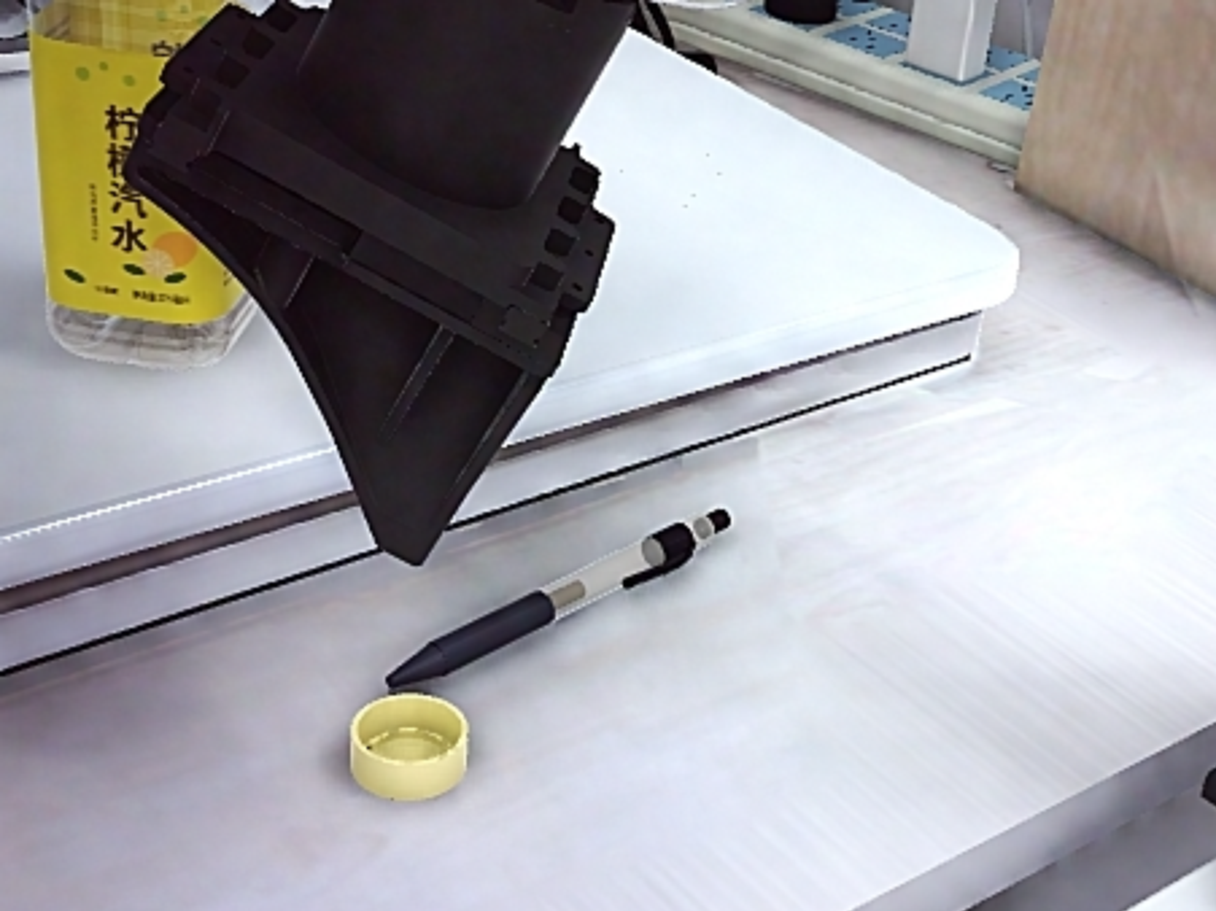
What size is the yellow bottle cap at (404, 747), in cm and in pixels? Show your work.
Real size ~ 3.0 cm
Endpoints: (350, 747), (466, 747)
Size in pixels = 466 - 350 = 116 px
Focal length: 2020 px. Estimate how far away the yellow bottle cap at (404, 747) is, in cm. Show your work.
Distance = focal length * real size / size in pixels = 2020 * 3.0 / 116 = 52.2 cm
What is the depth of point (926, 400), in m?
0.780
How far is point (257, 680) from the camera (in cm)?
57.5
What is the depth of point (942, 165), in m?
0.994
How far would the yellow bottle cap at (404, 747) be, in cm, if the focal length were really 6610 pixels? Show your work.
Distance = focal length * real size / size in pixels = 6610 * 3.0 / 116 = 170.9 cm
